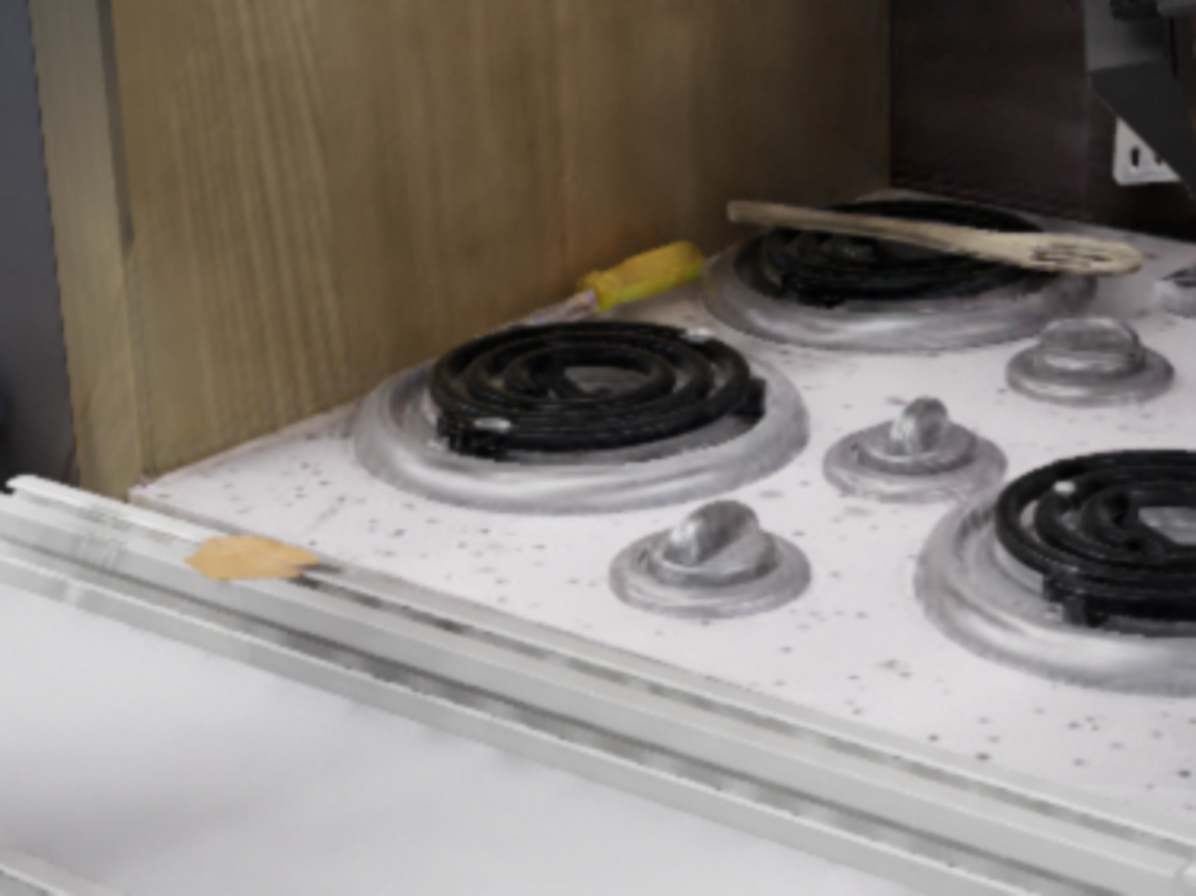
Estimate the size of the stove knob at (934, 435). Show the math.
Actual span ≈ 3.3 cm
Edge pixels: (861, 435), (975, 435)
Span in pixels = 975 - 861 = 114 px
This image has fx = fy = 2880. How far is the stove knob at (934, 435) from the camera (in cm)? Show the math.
Depth = focal length * actual span / span in pixels = 2880 * 3.3 / 114 = 83.4 cm
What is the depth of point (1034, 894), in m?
0.515
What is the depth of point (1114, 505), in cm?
76.8
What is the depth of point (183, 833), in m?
0.560
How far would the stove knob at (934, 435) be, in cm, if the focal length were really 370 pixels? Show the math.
Depth = focal length * actual span / span in pixels = 370 * 3.3 / 114 = 10.7 cm
